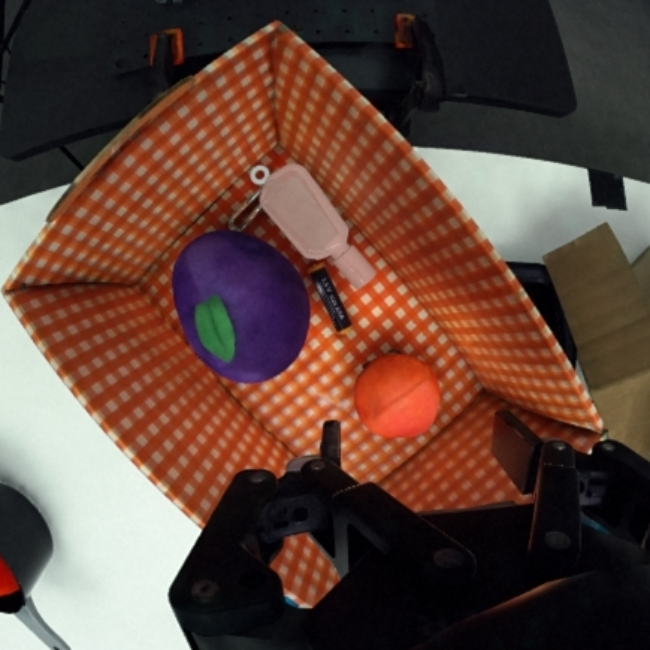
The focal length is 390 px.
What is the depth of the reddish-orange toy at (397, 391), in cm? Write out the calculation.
Real size ≈ 4.8 cm
Edges: (397, 351), (397, 437)
Size in pixels = 437 − 351 = 86 px
Distance = focal length × real size / size in pixels = 390 × 4.8 / 86 = 21.8 cm
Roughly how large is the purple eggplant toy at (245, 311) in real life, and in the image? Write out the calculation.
Real size ≈ 7.9 cm
Edges: (206, 233), (277, 374)
Size in pixels = √((277 − 206)² + (374 − 233)²) = 158 px
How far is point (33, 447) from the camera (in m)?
0.277
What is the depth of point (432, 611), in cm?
6.2
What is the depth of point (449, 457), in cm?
23.6
